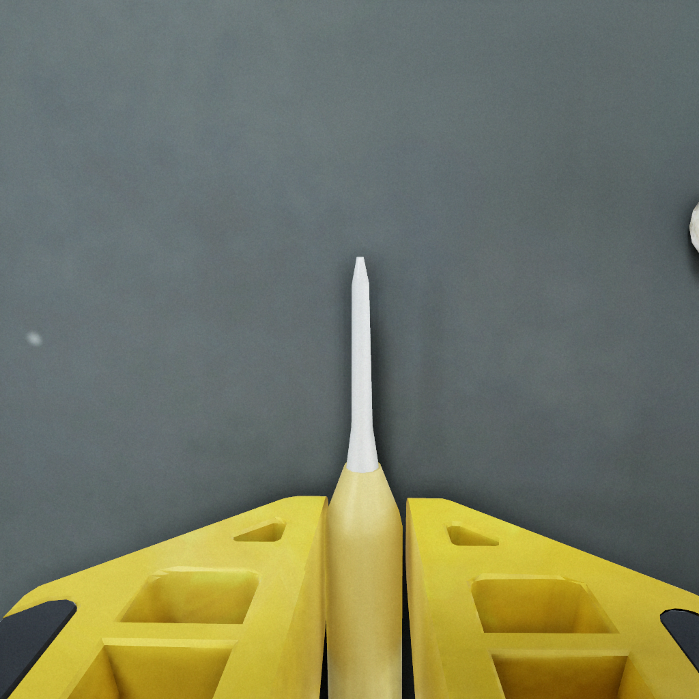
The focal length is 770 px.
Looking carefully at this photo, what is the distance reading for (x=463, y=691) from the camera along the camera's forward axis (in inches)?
2.24

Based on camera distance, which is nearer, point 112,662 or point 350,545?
point 112,662

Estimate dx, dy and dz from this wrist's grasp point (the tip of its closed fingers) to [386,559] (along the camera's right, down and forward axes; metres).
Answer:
(0.002, 0.002, -0.008)

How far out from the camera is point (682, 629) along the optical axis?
0.07m

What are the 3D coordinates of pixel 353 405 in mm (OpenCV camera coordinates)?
(0, 6, 89)

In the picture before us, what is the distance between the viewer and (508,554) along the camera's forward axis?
0.258 ft

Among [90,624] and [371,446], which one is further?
[371,446]

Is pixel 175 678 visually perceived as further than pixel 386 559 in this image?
No

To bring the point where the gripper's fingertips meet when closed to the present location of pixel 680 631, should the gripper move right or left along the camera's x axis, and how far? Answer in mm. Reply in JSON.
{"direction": "right", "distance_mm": 26}

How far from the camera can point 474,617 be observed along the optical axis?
6.7 centimetres

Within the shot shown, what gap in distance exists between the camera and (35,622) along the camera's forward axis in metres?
0.07

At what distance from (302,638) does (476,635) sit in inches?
0.73

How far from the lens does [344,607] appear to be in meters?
0.09

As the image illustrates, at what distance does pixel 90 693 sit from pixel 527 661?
35 mm

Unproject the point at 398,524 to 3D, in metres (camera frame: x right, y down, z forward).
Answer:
(0.006, 0.021, 0.092)

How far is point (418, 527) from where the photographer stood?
85mm

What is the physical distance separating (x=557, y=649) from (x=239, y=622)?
0.111ft

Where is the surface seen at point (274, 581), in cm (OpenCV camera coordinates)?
(-0.7, 2.2, 7.4)

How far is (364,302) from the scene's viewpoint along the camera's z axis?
0.282ft

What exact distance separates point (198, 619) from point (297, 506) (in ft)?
0.06

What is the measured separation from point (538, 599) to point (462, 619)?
0.01 m

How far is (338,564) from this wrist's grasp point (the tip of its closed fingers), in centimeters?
0.8

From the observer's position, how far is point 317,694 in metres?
0.09
